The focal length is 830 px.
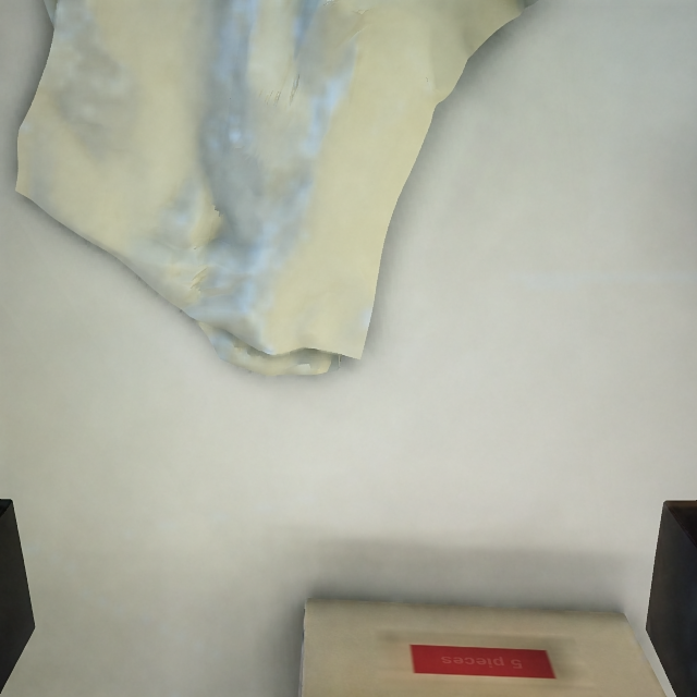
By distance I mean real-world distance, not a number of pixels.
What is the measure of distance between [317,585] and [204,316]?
123mm

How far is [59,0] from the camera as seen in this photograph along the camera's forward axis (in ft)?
0.80

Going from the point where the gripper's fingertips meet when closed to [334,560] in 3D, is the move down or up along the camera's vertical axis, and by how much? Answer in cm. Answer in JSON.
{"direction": "down", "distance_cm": 6.0}

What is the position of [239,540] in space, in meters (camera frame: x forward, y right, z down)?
(0.327, -0.043, 0.075)

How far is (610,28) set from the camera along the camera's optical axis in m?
0.26

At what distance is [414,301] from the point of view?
293 millimetres

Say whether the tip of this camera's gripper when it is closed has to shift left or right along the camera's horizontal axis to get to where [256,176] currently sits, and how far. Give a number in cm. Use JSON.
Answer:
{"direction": "left", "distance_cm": 2.6}

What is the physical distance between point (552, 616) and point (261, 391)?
5.93 inches

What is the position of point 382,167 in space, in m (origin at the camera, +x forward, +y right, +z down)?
(0.242, 0.010, -0.053)

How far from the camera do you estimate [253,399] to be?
30.5 cm

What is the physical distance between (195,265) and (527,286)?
115 millimetres

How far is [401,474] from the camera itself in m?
0.32

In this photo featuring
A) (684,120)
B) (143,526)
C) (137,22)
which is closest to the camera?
(137,22)

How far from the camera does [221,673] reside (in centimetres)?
35.0

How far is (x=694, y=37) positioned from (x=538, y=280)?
9.1 centimetres

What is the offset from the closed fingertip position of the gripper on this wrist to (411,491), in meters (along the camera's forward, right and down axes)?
(0.194, 0.026, 0.031)

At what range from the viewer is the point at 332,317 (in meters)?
0.28

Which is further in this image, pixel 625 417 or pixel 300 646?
pixel 300 646

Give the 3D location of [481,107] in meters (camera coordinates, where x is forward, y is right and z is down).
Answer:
(0.270, 0.043, -0.078)

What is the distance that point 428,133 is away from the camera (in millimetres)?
273

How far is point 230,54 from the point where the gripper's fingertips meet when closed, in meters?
0.16

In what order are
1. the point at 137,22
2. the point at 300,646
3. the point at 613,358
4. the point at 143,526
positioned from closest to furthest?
the point at 137,22 < the point at 613,358 < the point at 143,526 < the point at 300,646

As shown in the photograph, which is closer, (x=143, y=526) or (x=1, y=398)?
(x=1, y=398)

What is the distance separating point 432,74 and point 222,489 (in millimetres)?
172

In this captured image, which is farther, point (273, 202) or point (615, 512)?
point (615, 512)

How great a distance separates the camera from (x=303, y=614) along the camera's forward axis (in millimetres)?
340

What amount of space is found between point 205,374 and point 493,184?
12.1cm
